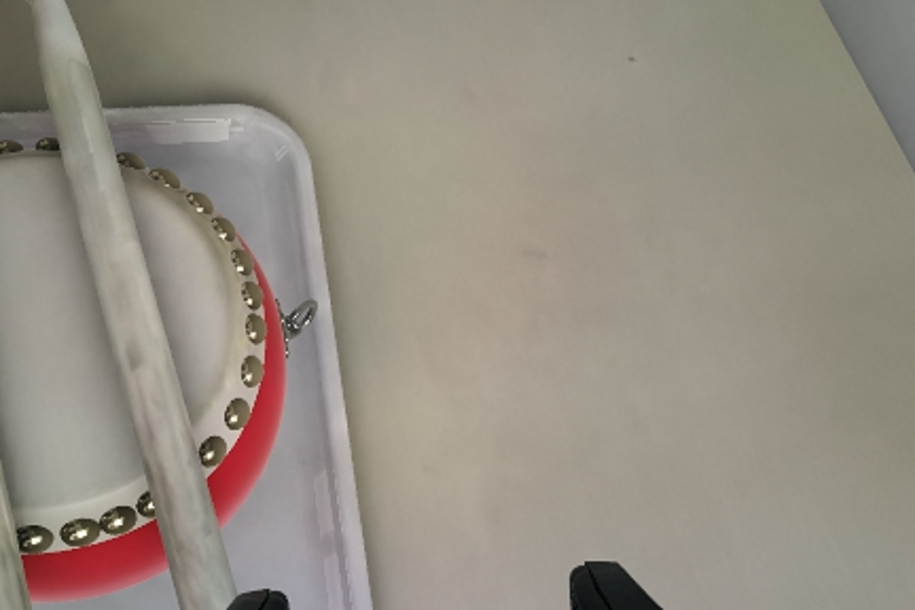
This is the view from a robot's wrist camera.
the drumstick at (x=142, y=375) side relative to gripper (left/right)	left
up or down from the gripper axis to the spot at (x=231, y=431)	down
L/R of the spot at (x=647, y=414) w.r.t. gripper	right
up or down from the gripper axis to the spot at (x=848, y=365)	down
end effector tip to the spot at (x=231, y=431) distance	15.0 centimeters
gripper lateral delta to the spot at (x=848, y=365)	19.9 centimeters to the right
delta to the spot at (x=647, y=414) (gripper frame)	9.8 centimeters to the right, 7.1 centimeters down, 26.5 centimeters forward
